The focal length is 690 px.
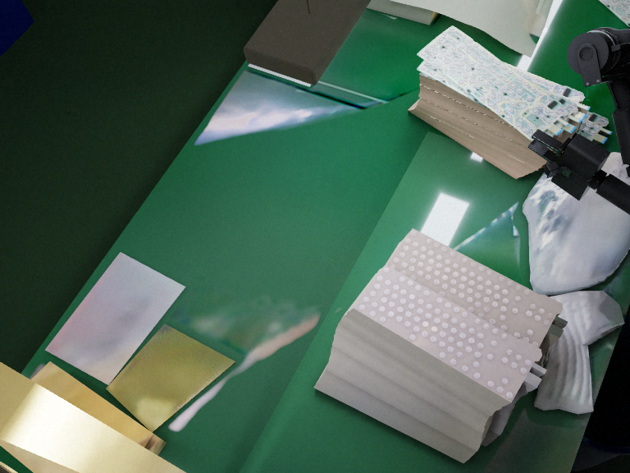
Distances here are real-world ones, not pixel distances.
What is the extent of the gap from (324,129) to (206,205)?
378mm

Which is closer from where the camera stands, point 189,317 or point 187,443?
point 187,443

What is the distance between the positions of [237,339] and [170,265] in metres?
0.272

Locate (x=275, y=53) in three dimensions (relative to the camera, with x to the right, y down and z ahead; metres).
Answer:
(-0.054, -0.246, 0.928)

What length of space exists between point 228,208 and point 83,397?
0.579 meters

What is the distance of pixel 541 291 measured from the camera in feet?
5.061

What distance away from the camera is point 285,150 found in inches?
72.34

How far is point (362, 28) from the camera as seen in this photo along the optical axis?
2.011 m

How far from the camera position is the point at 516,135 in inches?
62.81

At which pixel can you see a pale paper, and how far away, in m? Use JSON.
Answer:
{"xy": [84, 345], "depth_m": 1.638}

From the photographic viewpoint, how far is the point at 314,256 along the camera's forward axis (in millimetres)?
1675

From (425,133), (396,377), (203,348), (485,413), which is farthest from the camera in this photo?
(425,133)

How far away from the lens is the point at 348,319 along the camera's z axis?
4.606ft

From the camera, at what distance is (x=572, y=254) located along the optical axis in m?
1.549

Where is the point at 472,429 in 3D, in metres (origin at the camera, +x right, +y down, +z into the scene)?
(0.307, 0.374, 1.337)

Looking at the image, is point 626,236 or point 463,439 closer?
point 463,439

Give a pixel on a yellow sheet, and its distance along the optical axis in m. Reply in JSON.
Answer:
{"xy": [158, 384], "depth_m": 1.567}

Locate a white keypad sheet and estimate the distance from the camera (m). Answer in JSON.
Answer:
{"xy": [530, 105], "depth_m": 1.525}

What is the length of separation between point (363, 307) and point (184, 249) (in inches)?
22.25

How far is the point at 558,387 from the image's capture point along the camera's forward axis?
4.695ft
